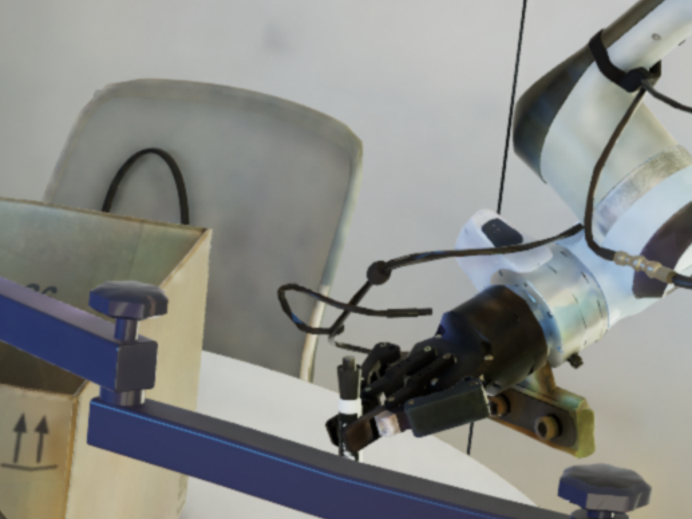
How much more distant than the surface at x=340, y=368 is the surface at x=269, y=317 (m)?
0.97 m.
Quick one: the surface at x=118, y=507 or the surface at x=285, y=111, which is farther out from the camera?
The surface at x=285, y=111.
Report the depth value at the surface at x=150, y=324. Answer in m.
1.75 m.
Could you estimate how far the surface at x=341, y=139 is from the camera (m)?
2.62 m.
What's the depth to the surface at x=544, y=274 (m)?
1.75 m.
